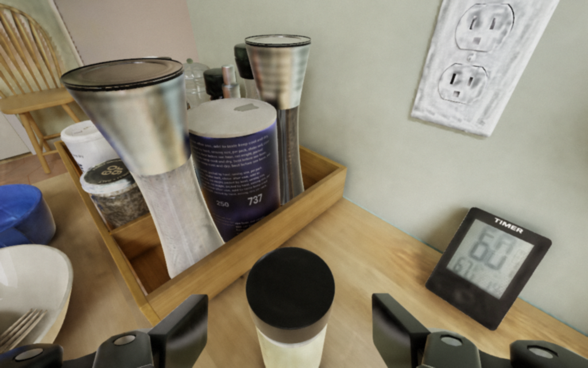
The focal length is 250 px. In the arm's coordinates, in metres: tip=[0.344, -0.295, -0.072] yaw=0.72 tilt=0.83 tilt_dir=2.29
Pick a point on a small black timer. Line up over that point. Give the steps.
Small black timer: pixel (482, 260)
Going straight down, the gripper lands at: (291, 319)
Offset right in the image ≈ 0.167 m
Offset up in the image ≈ 0.075 m
Image right, in the arm's axes = (cos(yaw), sin(yaw)) = (cos(0.72), sin(0.72)) = (0.752, 0.659)
Image up, in the arm's axes = (-sin(yaw), cos(yaw)) = (-0.659, 0.752)
Move = offset right × image right + offset up × image up = 0.167 × (0.752, 0.659) + 0.075 × (-0.659, 0.752) = (0.076, 0.166) m
Target = tip + move = (0.344, -0.295) + (0.076, 0.166) = (0.420, -0.129) m
Length of the move = √(0.076² + 0.166²) = 0.183 m
Lined up to begin with (within 0.02 m)? 0.183 ≥ 0.02, so no
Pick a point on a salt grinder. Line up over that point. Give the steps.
Salt grinder: pixel (177, 220)
Going straight down, the gripper lands at: (291, 319)
Offset right in the image ≈ -0.092 m
Offset up in the image ≈ 0.085 m
Image right, in the arm's axes = (cos(yaw), sin(yaw)) = (cos(0.72), sin(0.72)) = (0.752, 0.659)
Image up, in the arm's axes = (-sin(yaw), cos(yaw)) = (-0.659, 0.752)
Move = offset right × image right + offset up × image up = -0.092 × (0.752, 0.659) + 0.085 × (-0.659, 0.752) = (-0.125, 0.003) m
Target = tip + move = (0.344, -0.295) + (-0.125, 0.003) = (0.219, -0.292) m
Length of the move = √((-0.125)² + 0.003²) = 0.125 m
Lined up to begin with (within 0.02 m)? 0.125 ≥ 0.02, so no
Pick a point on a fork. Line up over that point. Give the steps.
Fork: pixel (18, 321)
Going straight down, the gripper lands at: (291, 319)
Offset right in the image ≈ -0.234 m
Offset up in the image ≈ 0.041 m
Image right, in the arm's axes = (cos(yaw), sin(yaw)) = (cos(0.72), sin(0.72)) = (0.752, 0.659)
Image up, in the arm's axes = (-sin(yaw), cos(yaw)) = (-0.659, 0.752)
Move = offset right × image right + offset up × image up = -0.234 × (0.752, 0.659) + 0.041 × (-0.659, 0.752) = (-0.203, -0.123) m
Target = tip + move = (0.344, -0.295) + (-0.203, -0.123) = (0.141, -0.418) m
Length of the move = √((-0.203)² + (-0.123)²) = 0.237 m
Lined up to begin with (within 0.02 m)? 0.237 ≥ 0.02, so no
